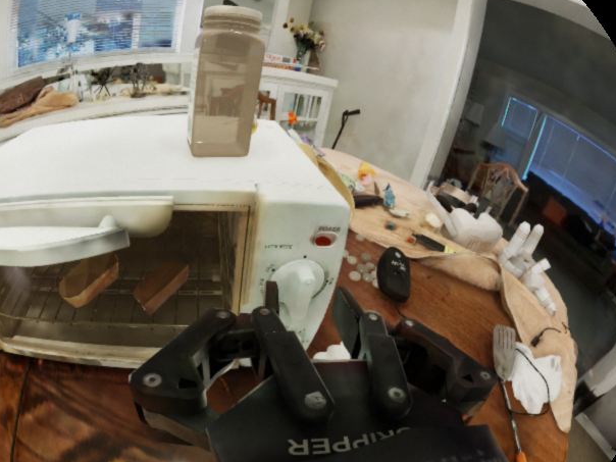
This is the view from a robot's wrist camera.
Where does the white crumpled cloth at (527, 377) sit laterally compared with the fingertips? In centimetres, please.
Right 36.9 centimeters.
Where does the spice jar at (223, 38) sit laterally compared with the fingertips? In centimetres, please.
Left 4.9 centimeters.
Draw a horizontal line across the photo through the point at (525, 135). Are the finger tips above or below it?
Below.
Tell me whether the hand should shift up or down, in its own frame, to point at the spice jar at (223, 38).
Up.
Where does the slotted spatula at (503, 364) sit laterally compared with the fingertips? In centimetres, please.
Right 32.0 centimeters.
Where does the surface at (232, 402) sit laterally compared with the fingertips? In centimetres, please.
Left 6.0 centimeters.
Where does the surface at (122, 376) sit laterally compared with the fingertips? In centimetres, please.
Left 17.5 centimeters.
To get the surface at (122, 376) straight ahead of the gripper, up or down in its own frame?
Down.
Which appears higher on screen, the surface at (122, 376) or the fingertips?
The fingertips.
